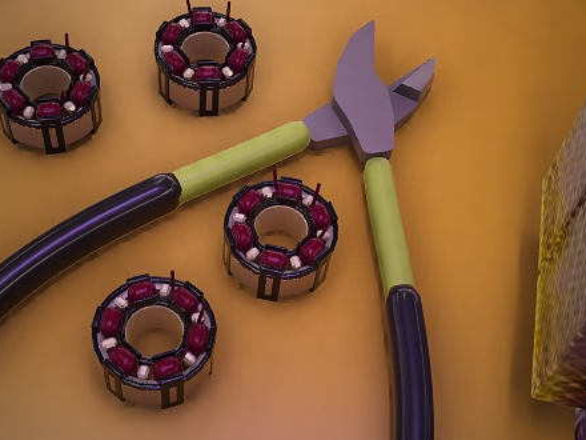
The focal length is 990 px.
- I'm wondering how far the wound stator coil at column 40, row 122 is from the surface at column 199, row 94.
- ~41 mm.
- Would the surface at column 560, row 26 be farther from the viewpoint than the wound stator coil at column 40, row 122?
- Yep.
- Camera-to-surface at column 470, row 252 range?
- ~245 mm.
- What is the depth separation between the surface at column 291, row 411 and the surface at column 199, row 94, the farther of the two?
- ~33 mm.
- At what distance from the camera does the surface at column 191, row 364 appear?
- ~209 mm.
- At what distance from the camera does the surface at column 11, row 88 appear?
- ~244 mm.
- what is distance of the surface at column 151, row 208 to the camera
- ~234 mm.
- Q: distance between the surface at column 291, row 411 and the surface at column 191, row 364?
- ~26 mm.
